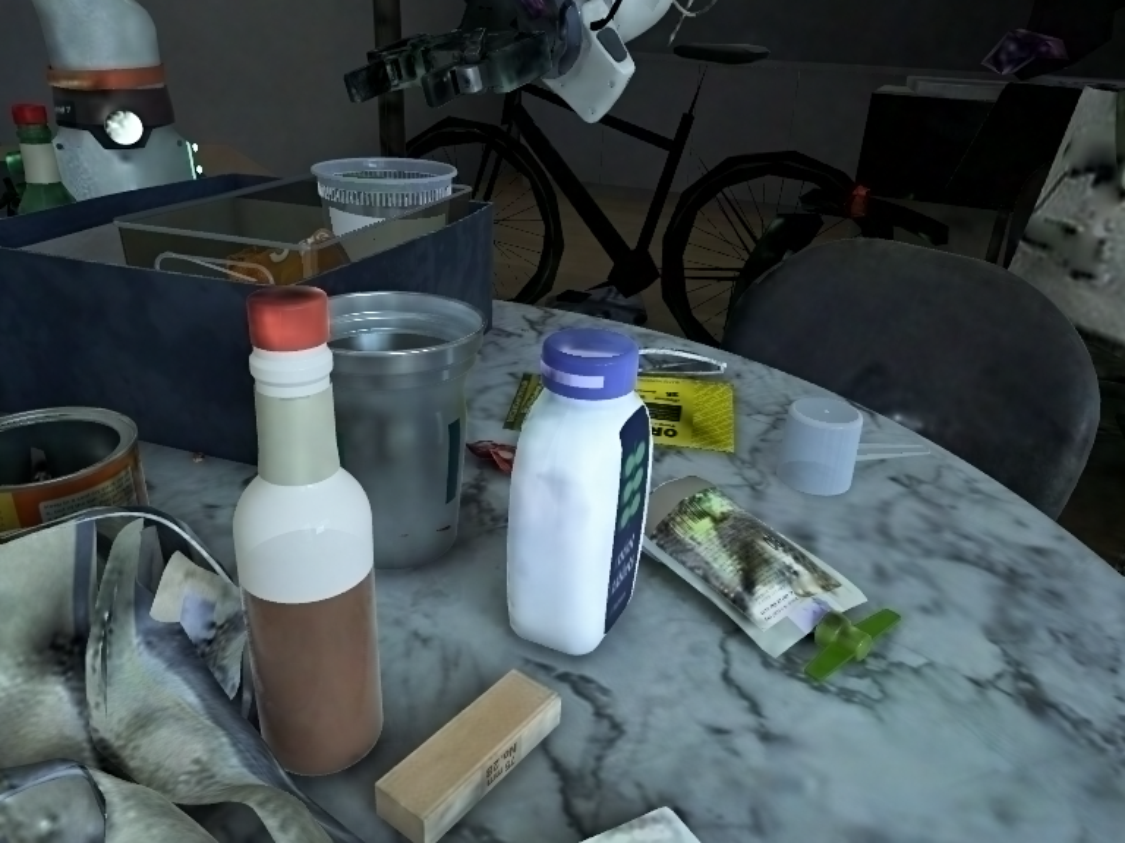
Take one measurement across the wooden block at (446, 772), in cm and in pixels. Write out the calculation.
True size ≈ 7.6 cm
Edges: (392, 825), (541, 683)
Size in pixels = √((541 - 392)² + (825 - 683)²) = 206 px
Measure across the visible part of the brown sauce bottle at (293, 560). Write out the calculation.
True size ≈ 4.4 cm
Edges: (237, 564), (373, 556)
Size in pixels = √((373 - 237)² + (564 - 556)²) = 136 px
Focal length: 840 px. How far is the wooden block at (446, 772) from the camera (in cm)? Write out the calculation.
Depth = focal length × true size / size in pixels = 840 × 7.6 / 206 = 31.0 cm
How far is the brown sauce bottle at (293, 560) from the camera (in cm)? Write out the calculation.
Depth = focal length × true size / size in pixels = 840 × 4.4 / 136 = 27.2 cm
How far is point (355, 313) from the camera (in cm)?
44.1
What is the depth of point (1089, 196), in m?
1.592
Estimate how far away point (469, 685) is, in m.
0.354
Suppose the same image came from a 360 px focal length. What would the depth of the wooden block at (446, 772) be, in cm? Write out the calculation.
Depth = focal length × true size / size in pixels = 360 × 7.6 / 206 = 13.3 cm
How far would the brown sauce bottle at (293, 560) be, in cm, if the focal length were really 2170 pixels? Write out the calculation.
Depth = focal length × true size / size in pixels = 2170 × 4.4 / 136 = 70.2 cm
